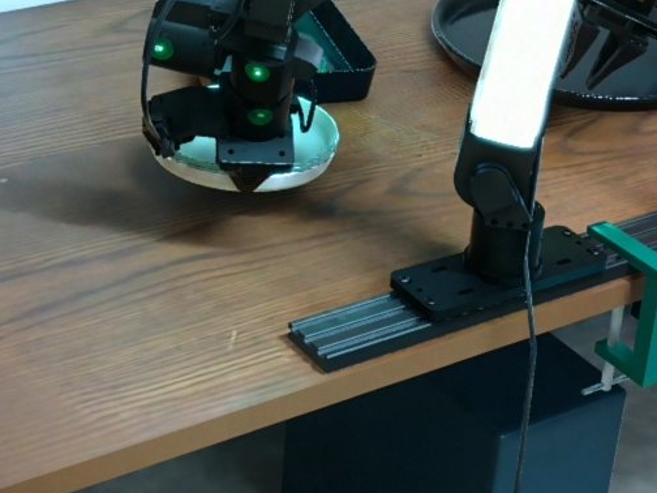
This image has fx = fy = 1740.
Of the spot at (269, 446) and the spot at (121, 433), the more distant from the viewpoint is the spot at (269, 446).
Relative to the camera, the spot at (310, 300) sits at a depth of 154 cm.
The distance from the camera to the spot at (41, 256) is 157 cm.
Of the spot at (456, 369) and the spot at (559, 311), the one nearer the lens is the spot at (559, 311).
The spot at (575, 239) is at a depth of 159 cm.
